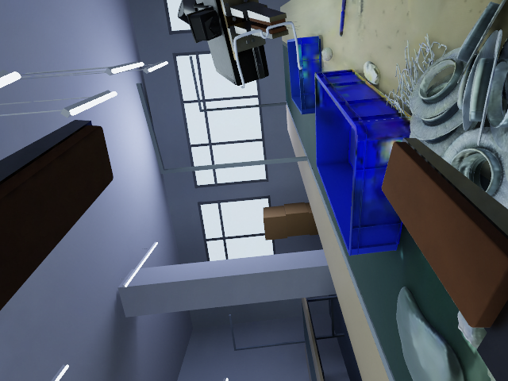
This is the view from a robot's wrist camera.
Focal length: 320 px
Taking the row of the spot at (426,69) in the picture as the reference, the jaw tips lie below it.
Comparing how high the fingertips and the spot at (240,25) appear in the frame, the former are lower.
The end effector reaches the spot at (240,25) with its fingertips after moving 19 mm to the left, 18 mm up and 289 mm forward.
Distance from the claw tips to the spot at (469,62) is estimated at 400 mm.
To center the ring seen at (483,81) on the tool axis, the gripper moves 237 mm to the right and 34 mm down.
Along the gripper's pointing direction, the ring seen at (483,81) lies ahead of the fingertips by 258 mm.
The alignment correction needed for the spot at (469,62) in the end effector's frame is 249 mm to the right and 23 mm down.
